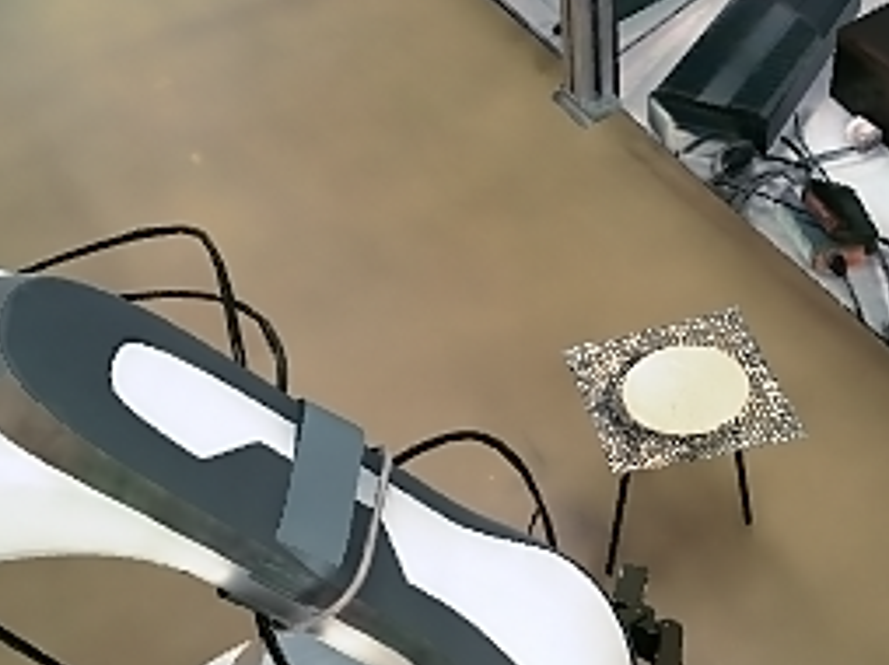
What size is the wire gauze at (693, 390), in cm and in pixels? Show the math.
Physical span ≈ 12.4 cm
Edge pixels: (588, 416), (772, 371)
Span in the image = √((772 − 588)² + (416 − 371)²) = 189 px
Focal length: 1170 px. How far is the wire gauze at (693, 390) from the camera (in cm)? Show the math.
Distance from the camera = focal length × physical span ÷ span in the image = 1170 × 12.4 ÷ 189 = 76.8 cm
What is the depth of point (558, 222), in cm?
110.2
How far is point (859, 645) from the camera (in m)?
0.775
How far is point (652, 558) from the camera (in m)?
0.840
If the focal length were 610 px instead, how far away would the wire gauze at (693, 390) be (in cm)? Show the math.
Distance from the camera = focal length × physical span ÷ span in the image = 610 × 12.4 ÷ 189 = 40.0 cm
